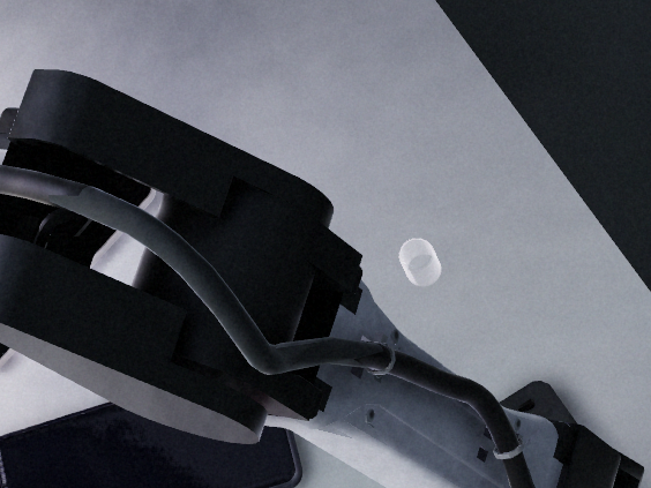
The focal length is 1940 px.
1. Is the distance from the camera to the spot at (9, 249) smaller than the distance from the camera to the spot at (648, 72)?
Yes.
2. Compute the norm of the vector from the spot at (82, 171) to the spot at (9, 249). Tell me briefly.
The spot at (9, 249) lies at a distance from the spot at (82, 171) of about 2.4in.
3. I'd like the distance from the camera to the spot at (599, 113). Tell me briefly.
From the viewpoint of this photo, the spot at (599, 113) is 79.0in away.
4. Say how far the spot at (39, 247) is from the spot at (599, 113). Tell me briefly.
The distance from the spot at (39, 247) to the spot at (599, 113) is 55.9in.
